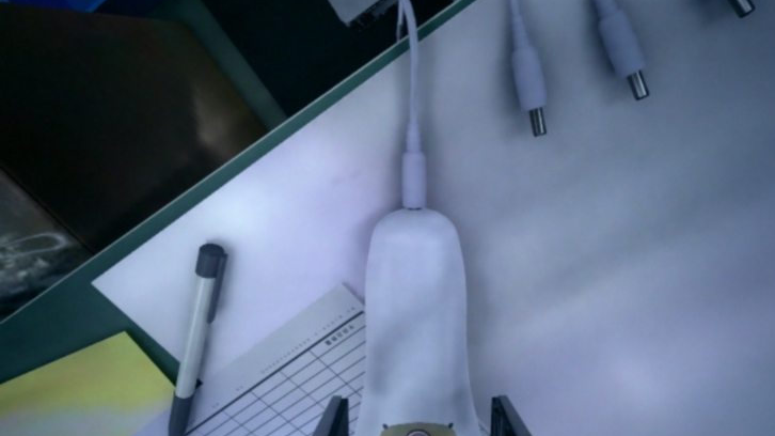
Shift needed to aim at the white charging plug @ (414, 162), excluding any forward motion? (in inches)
left: 0.1, then up: 4.2
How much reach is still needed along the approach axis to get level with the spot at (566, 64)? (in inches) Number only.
0.4
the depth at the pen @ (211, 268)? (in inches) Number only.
7.9
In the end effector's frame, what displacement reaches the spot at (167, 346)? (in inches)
left: 5.5, then up: 0.4, then forward: 2.3
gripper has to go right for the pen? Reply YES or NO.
NO
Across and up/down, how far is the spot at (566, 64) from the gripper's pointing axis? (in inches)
right: 2.4, then up: 5.9
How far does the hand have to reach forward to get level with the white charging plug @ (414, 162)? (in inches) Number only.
0.3
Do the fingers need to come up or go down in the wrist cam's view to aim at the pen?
up
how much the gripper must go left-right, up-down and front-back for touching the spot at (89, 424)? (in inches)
left: 7.9, then down: 1.8, then forward: 3.1
